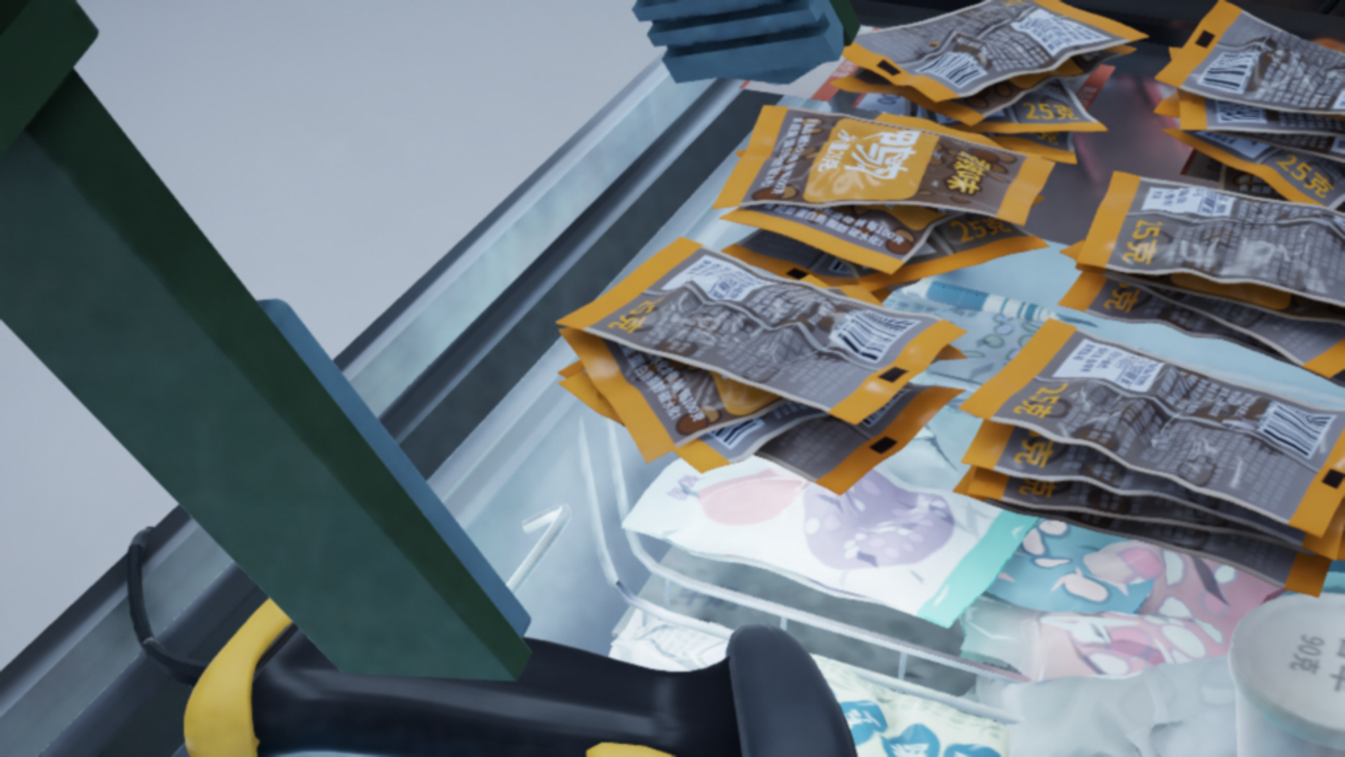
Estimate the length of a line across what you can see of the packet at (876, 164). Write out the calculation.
Real size ≈ 11.6 cm
Edge pixels: (742, 157), (1049, 174)
Size in the image = √((1049 − 742)² + (174 − 157)²) = 307 px
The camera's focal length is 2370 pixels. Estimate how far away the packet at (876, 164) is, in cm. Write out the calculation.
Distance from the camera = focal length × real size ÷ size in the image = 2370 × 11.6 ÷ 307 = 89.6 cm
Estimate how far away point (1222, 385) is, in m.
0.760
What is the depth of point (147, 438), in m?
0.219
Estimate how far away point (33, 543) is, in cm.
203.6
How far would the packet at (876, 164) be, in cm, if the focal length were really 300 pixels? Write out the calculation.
Distance from the camera = focal length × real size ÷ size in the image = 300 × 11.6 ÷ 307 = 11.3 cm
